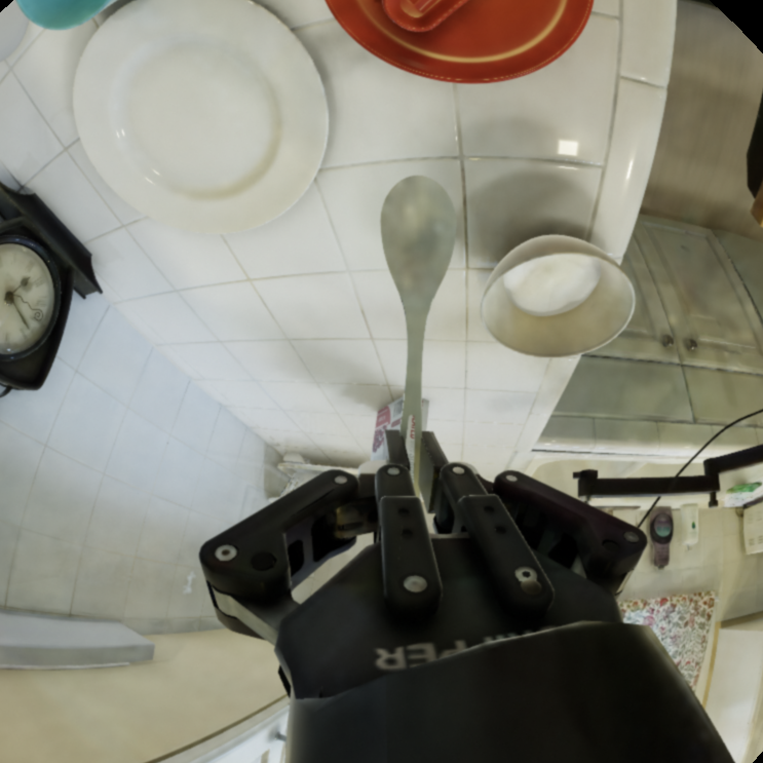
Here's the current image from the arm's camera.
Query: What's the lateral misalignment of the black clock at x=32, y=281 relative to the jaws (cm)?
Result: That's 37.8 cm left.
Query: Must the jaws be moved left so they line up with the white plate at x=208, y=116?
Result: Yes.
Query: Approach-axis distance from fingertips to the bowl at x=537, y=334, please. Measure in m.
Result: The bowl at x=537, y=334 is 0.149 m ahead.
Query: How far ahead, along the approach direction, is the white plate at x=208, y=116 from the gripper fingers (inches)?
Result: Looks like 3.7 in.
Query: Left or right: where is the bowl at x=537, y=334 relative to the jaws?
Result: Easy: right.
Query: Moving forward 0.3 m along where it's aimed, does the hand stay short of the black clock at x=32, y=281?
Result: No.
